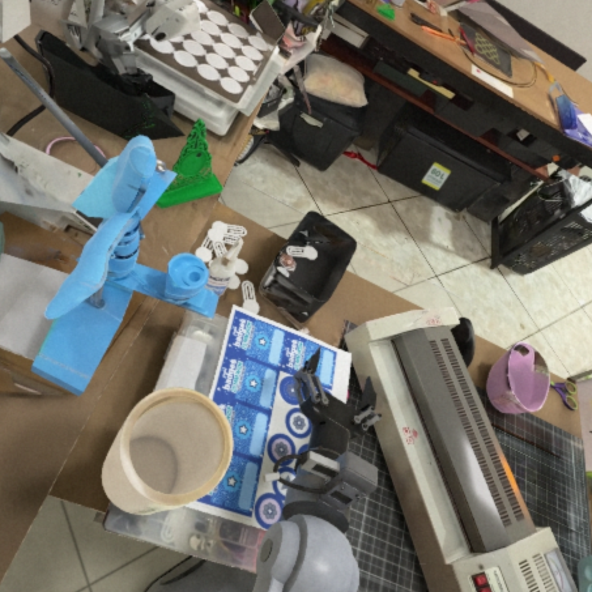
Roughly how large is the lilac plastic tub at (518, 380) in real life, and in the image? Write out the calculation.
True size ≈ 12.0 cm
Opposite edges: (488, 377), (550, 377)
Apparent size = 550 - 488 = 62 px
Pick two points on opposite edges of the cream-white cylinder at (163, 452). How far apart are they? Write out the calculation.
True size ≈ 9.7 cm
Opposite edges: (118, 430), (220, 480)
Apparent size = sqrt((220 - 118)^2 + (480 - 430)^2) = 114 px
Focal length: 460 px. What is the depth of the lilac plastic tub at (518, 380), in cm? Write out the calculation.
Depth = focal length * true size / apparent size = 460 * 12.0 / 62 = 89.0 cm
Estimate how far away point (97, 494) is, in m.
0.603
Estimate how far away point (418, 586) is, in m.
0.708
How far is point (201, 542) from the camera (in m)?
0.573
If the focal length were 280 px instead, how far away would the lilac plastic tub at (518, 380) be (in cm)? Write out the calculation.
Depth = focal length * true size / apparent size = 280 * 12.0 / 62 = 54.2 cm
